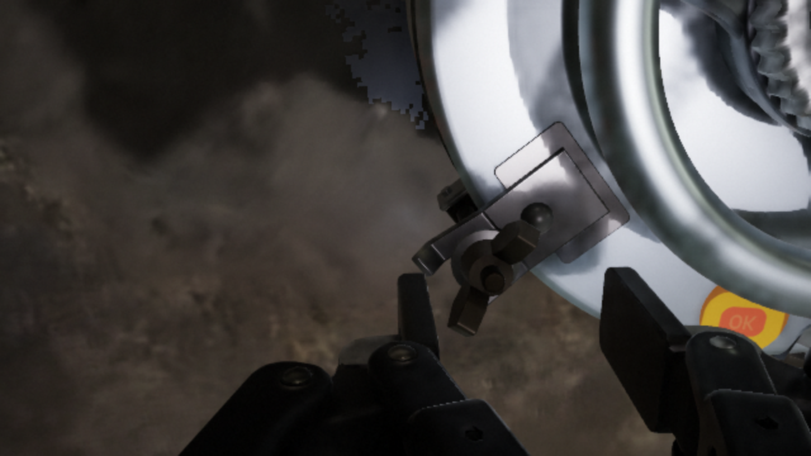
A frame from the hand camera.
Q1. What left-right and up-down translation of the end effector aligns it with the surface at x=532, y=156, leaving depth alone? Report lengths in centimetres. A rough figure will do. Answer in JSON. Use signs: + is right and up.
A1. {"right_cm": 1, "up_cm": 3}

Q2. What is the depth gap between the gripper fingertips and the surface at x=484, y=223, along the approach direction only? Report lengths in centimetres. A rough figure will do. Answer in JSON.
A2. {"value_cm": 4}

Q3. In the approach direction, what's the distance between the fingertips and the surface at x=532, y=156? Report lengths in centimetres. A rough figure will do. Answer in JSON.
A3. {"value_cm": 4}

